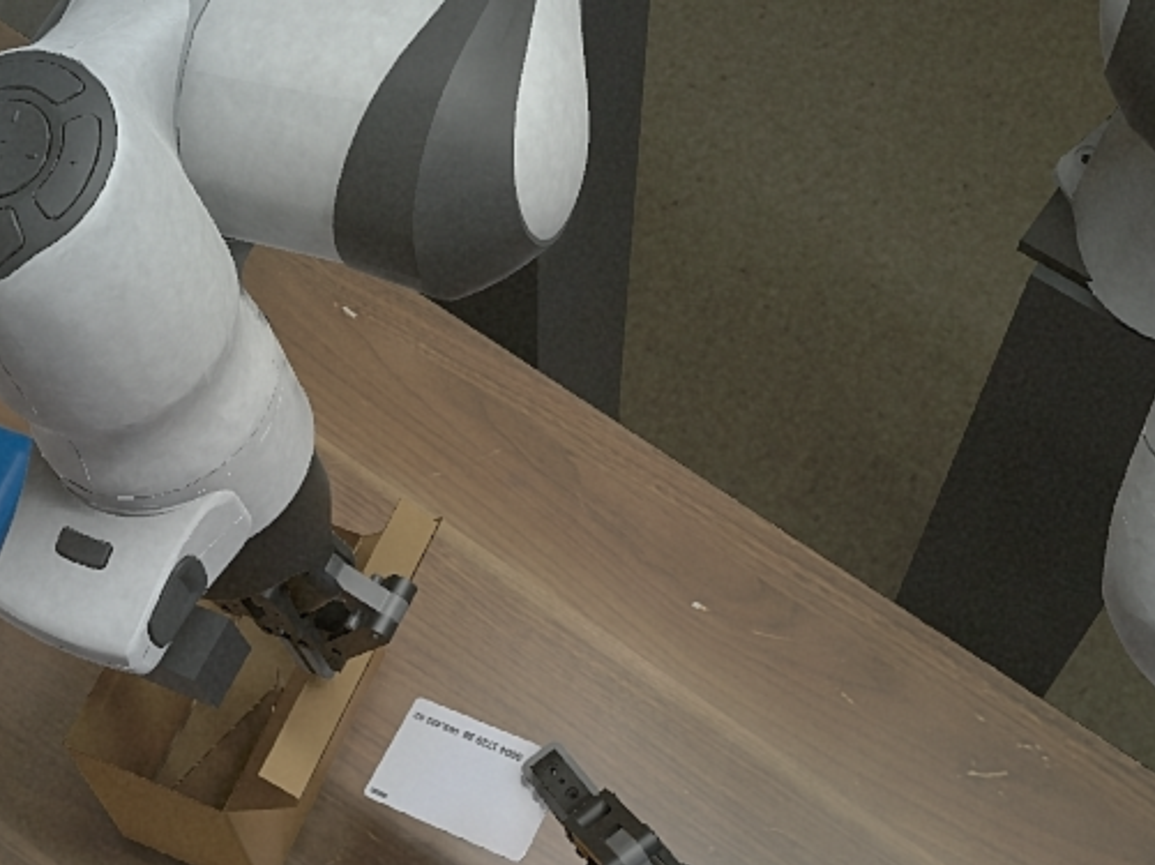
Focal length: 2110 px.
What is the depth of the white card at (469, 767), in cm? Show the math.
Real size ≈ 5.3 cm
Endpoints: (443, 829), (488, 726)
Size in pixels = √((488 − 443)² + (829 − 726)²) = 112 px
Distance from the camera = focal length × real size ÷ size in pixels = 2110 × 5.3 ÷ 112 = 99.8 cm
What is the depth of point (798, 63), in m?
2.365
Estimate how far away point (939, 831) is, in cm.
111.2
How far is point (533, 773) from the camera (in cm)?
95.3
